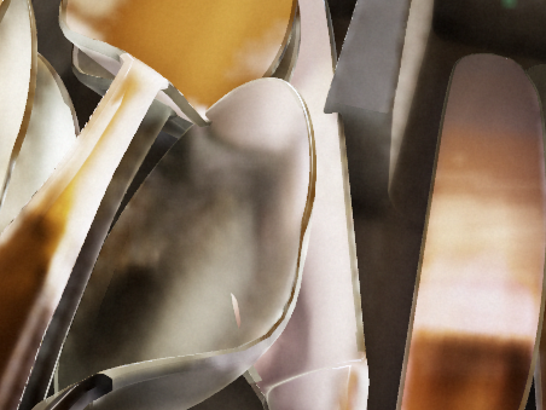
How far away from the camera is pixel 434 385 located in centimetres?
17.7

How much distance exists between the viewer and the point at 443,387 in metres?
0.176

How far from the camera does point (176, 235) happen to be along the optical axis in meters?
0.194

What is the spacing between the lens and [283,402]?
0.506 ft

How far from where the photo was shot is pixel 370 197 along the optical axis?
22.0 centimetres

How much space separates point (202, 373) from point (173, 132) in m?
0.070

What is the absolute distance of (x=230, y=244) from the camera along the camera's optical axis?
0.188 m

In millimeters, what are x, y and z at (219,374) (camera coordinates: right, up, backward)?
(-6, -19, -150)

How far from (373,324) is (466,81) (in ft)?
0.244

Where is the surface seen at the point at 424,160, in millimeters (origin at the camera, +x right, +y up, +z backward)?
(27, 8, -238)

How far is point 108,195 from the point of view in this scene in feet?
0.583

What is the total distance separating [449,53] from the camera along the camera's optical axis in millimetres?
276

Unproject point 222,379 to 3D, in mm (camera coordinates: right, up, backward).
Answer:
(-5, -19, -152)

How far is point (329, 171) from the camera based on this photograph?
0.651 ft
